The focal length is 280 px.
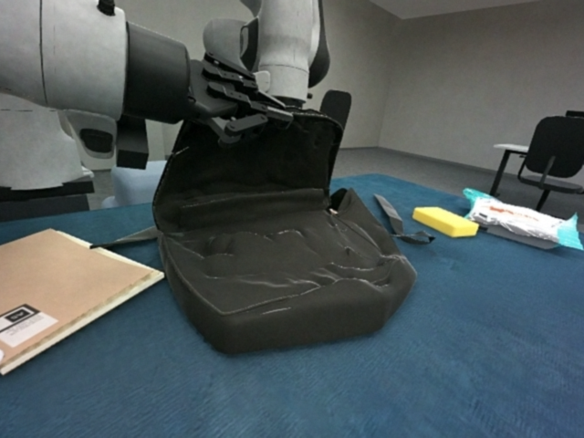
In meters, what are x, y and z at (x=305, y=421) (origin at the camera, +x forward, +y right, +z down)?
(0.209, 0.011, 0.153)

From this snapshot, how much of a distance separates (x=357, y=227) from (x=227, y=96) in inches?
11.98

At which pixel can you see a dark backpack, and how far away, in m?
[243, 267], 0.337 m

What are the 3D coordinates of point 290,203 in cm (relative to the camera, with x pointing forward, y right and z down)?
(47.1, -0.1, -2.7)

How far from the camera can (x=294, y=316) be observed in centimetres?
26.6

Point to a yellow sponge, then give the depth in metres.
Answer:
(444, 219), 0.560 metres

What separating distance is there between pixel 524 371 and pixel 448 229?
1.077 ft

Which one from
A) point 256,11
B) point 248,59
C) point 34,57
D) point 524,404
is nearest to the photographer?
point 34,57

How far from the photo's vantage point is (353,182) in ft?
2.932

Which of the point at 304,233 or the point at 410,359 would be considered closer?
the point at 410,359

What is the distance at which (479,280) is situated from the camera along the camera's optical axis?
0.402 metres

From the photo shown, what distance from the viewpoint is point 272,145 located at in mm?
393

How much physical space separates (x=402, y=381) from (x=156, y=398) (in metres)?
0.205

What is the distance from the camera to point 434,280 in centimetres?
39.4

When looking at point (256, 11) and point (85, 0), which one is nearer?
point (85, 0)

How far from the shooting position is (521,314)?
336mm

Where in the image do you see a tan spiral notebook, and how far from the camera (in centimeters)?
[60, 291], 30.7 centimeters

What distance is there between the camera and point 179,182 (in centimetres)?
39.2

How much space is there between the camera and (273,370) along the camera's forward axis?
247mm

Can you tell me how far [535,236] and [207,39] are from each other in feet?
2.857
